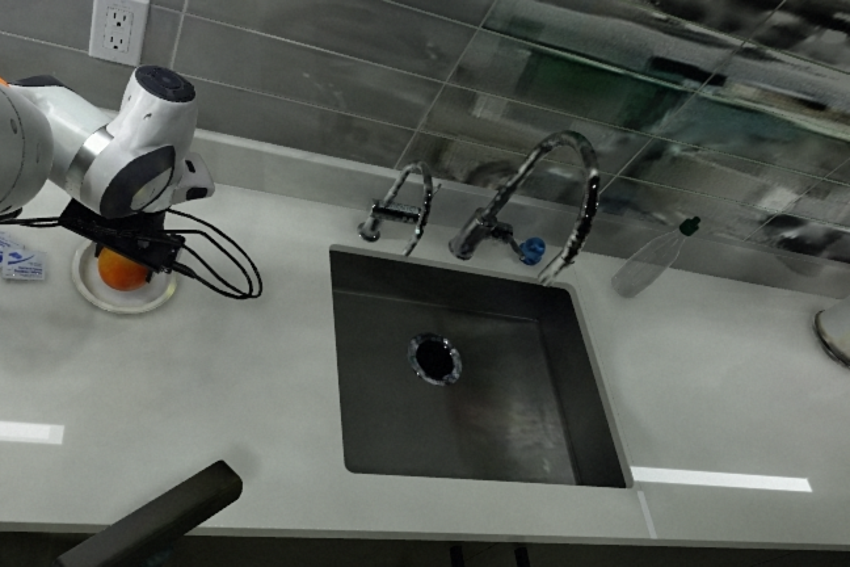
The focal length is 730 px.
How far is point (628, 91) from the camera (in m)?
1.18
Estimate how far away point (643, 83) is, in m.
1.17
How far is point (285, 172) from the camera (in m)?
1.25
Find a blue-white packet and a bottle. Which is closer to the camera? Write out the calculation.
Blue-white packet: pixel (12, 264), depth ~ 103.0 cm
Bottle: pixel (647, 268), depth ~ 139.6 cm
Depths: 103.0 < 139.6
Closer: blue-white packet
